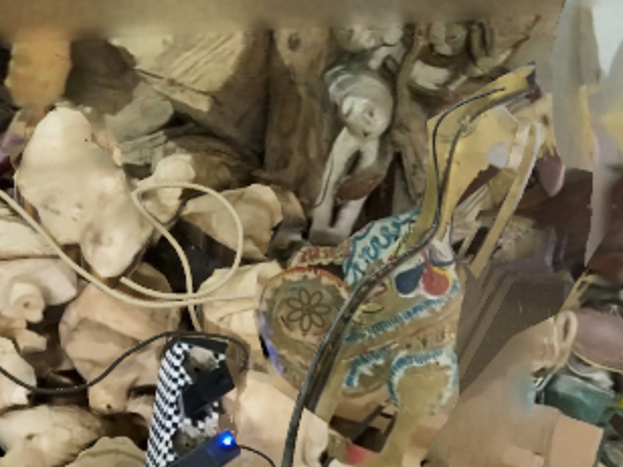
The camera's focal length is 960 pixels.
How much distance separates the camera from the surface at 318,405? around 703 mm
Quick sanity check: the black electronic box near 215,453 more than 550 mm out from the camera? yes
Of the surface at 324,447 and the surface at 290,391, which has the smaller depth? the surface at 290,391
